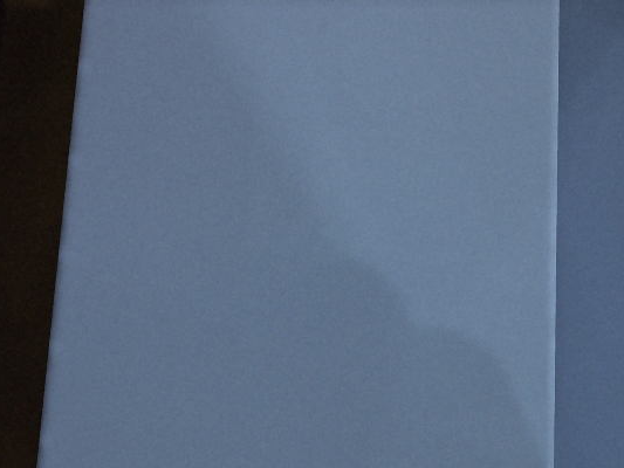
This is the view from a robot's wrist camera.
- Point (617, 221): less than 4 inches from camera? True or false?
- False
- Point (437, 107): less than 6 inches from camera? True or false?
- True
- Point (245, 32): less than 4 inches from camera? True or false?
- True
